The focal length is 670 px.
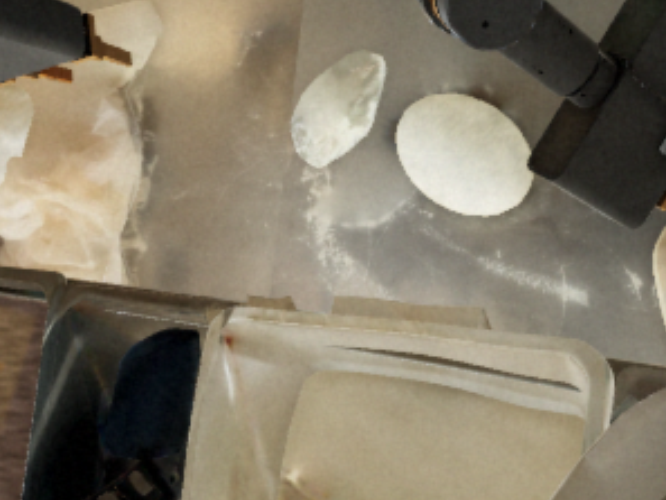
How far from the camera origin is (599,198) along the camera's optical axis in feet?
1.468

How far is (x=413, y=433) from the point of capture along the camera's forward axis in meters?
0.350

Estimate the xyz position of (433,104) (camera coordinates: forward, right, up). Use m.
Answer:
(0.691, 0.107, 0.151)

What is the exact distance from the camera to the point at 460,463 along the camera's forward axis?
0.336m

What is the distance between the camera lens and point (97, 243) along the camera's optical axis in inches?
36.54

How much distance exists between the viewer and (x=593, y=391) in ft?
0.806

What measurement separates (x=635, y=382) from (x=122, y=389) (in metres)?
0.310

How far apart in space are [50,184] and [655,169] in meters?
0.718

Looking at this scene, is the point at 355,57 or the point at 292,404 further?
the point at 355,57

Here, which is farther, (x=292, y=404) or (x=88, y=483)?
(x=88, y=483)

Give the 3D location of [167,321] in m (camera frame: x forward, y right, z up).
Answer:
(0.419, -0.096, -0.043)

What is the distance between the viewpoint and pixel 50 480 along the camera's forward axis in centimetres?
44.8

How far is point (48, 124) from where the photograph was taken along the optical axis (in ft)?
2.972

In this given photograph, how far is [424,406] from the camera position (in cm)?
34.9

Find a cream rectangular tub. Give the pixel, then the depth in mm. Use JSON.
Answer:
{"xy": [256, 368], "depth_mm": 368}

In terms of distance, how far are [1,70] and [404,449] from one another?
49.8 cm

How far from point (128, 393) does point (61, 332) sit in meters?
0.059
